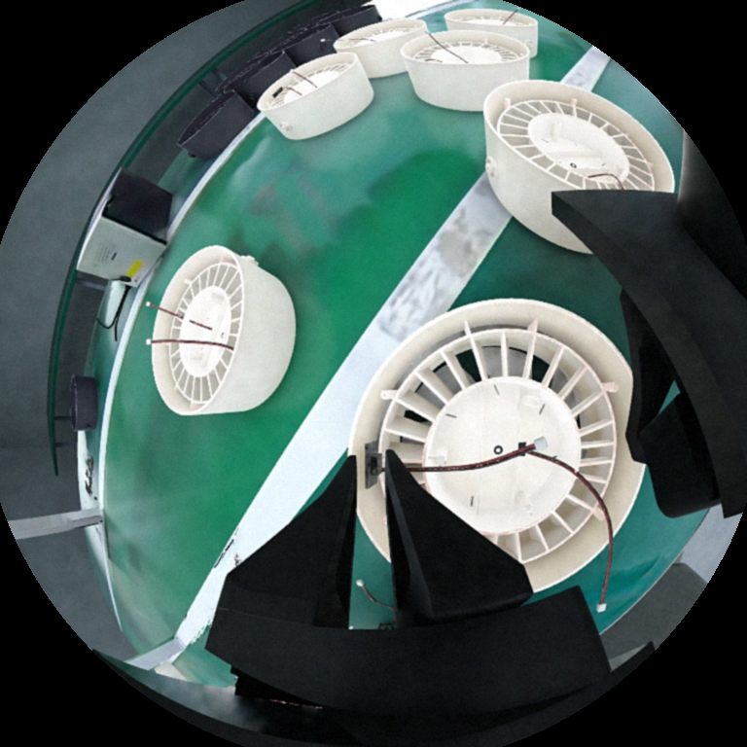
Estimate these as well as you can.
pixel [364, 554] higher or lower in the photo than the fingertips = lower
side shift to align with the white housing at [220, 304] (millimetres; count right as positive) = -138
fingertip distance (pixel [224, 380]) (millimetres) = 114
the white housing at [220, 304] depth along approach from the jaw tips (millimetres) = 143
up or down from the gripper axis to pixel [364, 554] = down
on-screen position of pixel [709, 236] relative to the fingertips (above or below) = above
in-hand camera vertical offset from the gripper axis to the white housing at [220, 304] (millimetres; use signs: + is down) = -45
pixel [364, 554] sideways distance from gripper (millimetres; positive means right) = -6
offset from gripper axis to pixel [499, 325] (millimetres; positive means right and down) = (68, -48)
